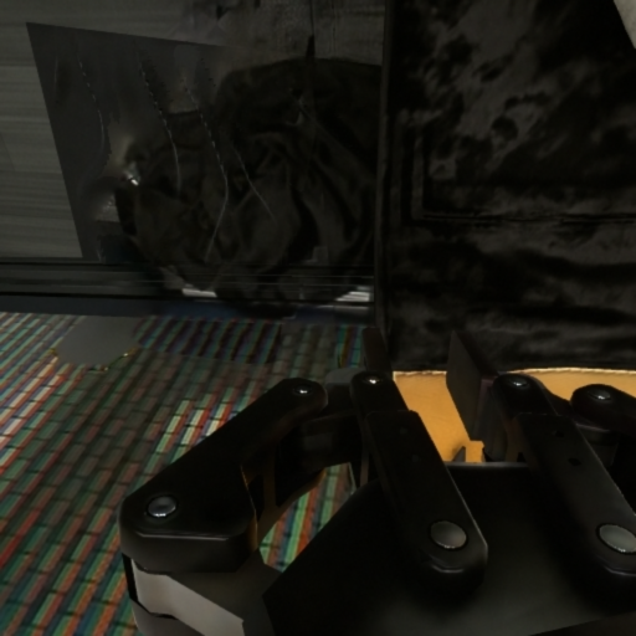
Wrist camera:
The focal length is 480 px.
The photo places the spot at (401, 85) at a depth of 17.4 cm.
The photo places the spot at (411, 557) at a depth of 7.1 cm.
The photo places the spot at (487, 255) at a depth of 20.6 cm.
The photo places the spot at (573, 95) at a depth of 16.4 cm.
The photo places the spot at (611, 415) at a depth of 11.2 cm.
